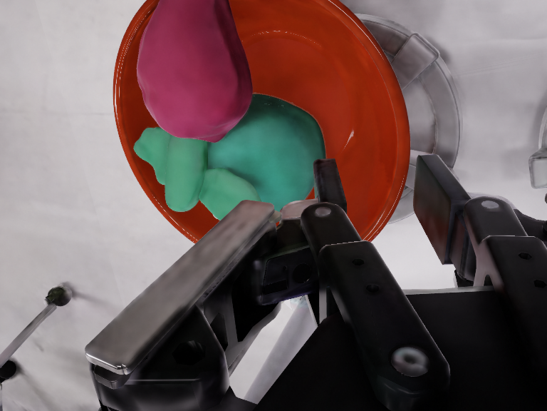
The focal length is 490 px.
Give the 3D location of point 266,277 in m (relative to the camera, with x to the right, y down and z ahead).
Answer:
(-0.002, 0.018, 0.122)

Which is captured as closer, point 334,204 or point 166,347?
point 166,347

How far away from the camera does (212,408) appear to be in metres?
0.085

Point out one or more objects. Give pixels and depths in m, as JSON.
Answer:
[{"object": "pink beet", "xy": [186, 95], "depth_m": 0.210}]

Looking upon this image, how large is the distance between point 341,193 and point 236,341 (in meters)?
0.053

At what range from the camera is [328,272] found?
0.100m

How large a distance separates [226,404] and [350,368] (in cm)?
2.3

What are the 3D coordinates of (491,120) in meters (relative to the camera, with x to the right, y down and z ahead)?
(0.119, -0.046, 0.265)

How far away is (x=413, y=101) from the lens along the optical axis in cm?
27.1

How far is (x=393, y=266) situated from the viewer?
334 mm

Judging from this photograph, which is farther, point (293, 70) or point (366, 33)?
point (293, 70)

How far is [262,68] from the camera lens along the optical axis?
274 mm

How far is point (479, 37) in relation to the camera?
248mm

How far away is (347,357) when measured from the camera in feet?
0.280

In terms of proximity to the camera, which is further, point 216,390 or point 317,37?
point 317,37

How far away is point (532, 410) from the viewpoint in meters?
0.073

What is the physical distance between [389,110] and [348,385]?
6.43 inches

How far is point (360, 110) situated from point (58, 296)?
122.0 cm
